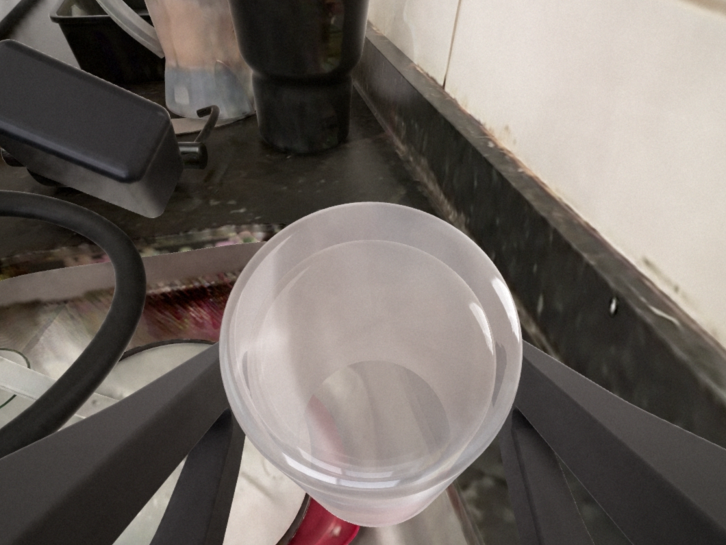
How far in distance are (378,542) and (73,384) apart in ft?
0.816

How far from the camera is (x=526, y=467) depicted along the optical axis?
0.077 meters

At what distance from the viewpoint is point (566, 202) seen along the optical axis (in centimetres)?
30.2

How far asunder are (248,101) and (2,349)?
349 millimetres

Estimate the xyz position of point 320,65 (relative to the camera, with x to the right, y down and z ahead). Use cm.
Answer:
(-3.9, -18.9, 41.8)

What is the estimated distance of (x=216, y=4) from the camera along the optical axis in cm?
45.9

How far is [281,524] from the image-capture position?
35.5cm

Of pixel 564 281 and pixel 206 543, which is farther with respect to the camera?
pixel 564 281

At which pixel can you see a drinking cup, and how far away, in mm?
(386, 358), 68 mm

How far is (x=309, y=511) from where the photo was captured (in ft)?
1.245

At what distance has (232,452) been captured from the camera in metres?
0.083

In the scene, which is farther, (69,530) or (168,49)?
(168,49)

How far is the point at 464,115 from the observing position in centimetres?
40.0

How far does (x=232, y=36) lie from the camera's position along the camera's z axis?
49.0cm

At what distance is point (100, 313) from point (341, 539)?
27.9cm

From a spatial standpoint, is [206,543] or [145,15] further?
[145,15]

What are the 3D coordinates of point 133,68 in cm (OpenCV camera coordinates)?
(-29.1, -26.0, 58.6)

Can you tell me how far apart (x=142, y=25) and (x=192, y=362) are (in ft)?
1.786
